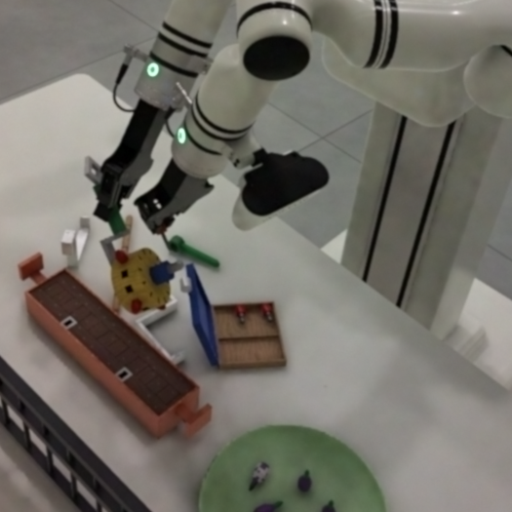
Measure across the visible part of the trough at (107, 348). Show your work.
Real span ≈ 7.4 cm
Endpoints: (87, 370), (130, 325)
Span in the image = sqrt((130 - 87)^2 + (370 - 325)^2) = 62 px
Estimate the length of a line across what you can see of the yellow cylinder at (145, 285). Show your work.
Real span ≈ 6.6 cm
Endpoints: (132, 252), (154, 308)
Span in the image = sqrt((154 - 132)^2 + (308 - 252)^2) = 60 px
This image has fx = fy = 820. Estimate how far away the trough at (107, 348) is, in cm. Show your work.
Distance = focal length * real span / span in the image = 820 * 7.4 / 62 = 97.9 cm
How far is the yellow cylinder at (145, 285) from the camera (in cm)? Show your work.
Distance = focal length * real span / span in the image = 820 * 6.6 / 60 = 90.2 cm
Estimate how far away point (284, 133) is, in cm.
261.0
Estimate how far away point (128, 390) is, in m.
0.931
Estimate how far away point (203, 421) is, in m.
0.907
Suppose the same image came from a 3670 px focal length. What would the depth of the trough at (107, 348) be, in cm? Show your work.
Distance = focal length * real span / span in the image = 3670 * 7.4 / 62 = 438.0 cm
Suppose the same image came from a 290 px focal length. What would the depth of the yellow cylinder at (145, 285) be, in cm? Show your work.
Distance = focal length * real span / span in the image = 290 * 6.6 / 60 = 31.9 cm
